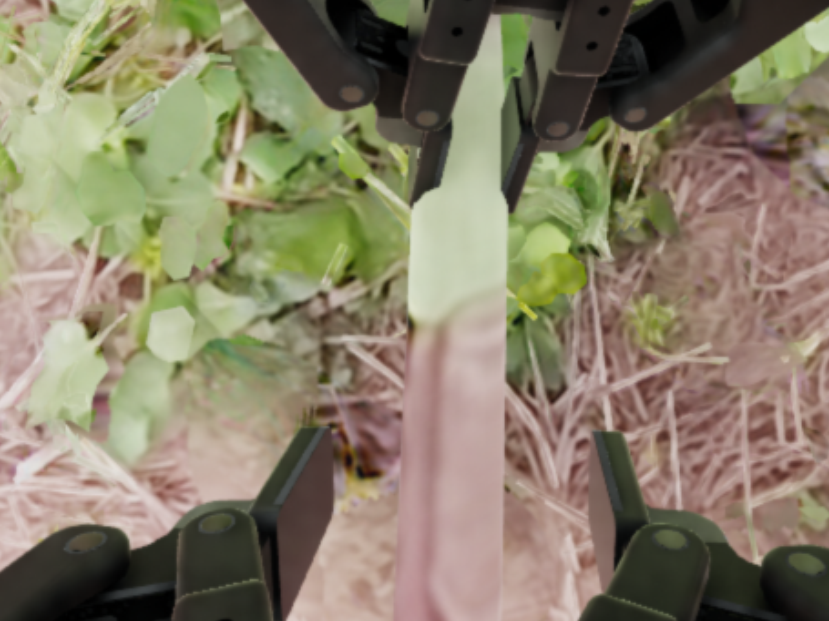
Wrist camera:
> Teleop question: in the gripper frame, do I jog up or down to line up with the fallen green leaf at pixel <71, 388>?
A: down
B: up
A
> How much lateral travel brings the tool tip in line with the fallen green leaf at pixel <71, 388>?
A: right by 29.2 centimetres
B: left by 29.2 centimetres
B
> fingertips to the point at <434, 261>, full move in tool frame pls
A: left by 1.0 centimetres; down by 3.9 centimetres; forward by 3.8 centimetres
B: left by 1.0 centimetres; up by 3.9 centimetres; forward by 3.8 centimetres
B
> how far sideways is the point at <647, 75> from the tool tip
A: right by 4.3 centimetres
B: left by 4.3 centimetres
A
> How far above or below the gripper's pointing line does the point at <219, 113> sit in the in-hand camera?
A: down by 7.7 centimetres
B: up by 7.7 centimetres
B
